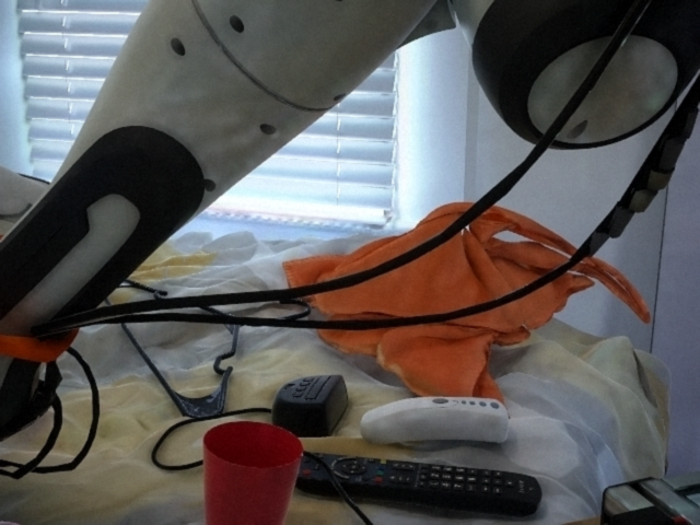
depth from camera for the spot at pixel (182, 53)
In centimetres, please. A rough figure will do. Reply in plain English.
Relative to the camera, the spot at pixel (182, 53) sits at a depth of 50 cm.
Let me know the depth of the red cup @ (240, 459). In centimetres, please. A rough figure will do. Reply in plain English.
From the lens, the red cup @ (240, 459) is about 81 cm away.
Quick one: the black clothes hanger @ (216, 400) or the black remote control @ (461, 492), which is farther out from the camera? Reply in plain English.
Comparing the black remote control @ (461, 492) with the black clothes hanger @ (216, 400), the object at greater depth is the black clothes hanger.
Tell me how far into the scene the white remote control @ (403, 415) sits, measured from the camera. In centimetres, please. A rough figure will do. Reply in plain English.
From the lens, the white remote control @ (403, 415) is about 93 cm away.
